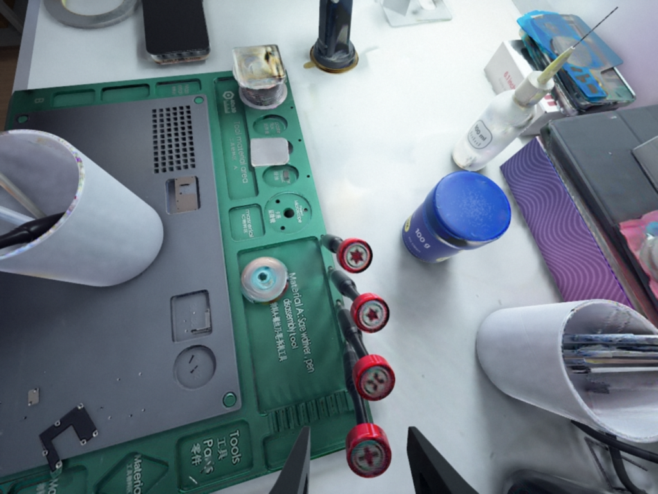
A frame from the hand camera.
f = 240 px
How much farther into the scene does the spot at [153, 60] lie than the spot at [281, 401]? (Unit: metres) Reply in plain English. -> Estimated 0.113 m.
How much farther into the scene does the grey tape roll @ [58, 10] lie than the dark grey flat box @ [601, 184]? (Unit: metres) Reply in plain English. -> Estimated 0.095 m.
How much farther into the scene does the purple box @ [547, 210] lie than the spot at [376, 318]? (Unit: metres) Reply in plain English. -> Estimated 0.138 m.
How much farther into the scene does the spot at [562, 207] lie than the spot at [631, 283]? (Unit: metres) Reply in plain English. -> Estimated 0.037 m.
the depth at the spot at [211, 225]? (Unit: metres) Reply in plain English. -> Approximately 0.228 m.
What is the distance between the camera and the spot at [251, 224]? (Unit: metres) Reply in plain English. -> 0.238 m or so.
